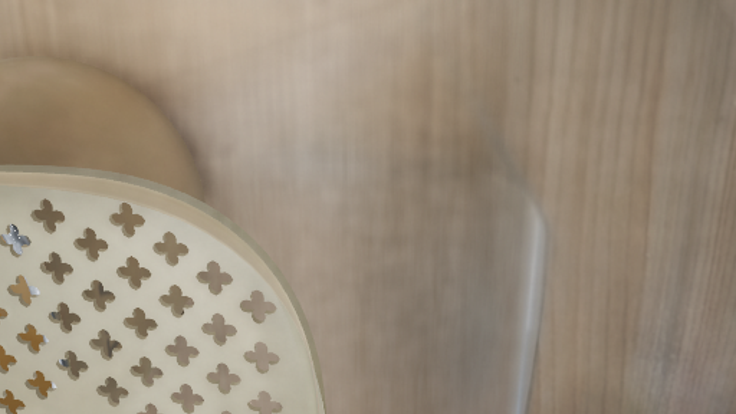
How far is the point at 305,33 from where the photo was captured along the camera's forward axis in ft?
0.964

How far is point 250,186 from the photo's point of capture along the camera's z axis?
319 millimetres

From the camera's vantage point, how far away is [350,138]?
30.7cm

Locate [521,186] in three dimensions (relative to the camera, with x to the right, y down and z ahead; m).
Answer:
(0.057, -0.008, 0.305)

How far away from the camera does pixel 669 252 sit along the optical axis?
306 mm

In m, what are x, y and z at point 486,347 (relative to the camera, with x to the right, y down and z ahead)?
(0.047, 0.056, 0.331)

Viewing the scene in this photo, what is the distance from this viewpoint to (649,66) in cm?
28.3

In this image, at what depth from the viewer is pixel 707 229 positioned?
30.1 centimetres

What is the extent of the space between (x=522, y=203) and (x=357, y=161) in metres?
0.064

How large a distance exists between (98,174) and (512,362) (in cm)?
21.3

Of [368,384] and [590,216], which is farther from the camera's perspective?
[368,384]

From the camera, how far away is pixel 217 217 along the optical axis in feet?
0.546

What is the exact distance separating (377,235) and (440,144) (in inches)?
1.77

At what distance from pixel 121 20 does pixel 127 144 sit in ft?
0.201

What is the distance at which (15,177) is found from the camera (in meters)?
0.156

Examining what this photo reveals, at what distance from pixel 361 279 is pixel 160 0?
13.5 cm

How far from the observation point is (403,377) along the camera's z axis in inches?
13.45

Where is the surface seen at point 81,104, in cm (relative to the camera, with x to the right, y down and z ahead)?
(-9.7, -3.5, 26.5)

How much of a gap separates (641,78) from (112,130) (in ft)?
0.600
